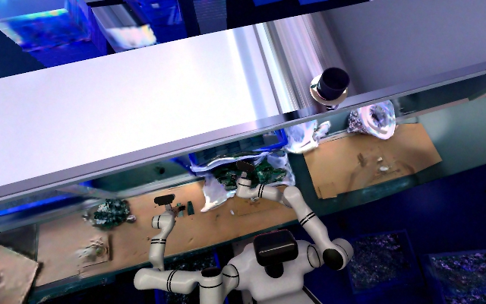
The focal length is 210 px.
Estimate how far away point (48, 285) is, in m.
1.117
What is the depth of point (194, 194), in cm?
127.2
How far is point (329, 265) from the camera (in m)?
0.726
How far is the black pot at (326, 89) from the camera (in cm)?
82.5
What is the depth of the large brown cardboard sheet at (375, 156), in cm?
142.5
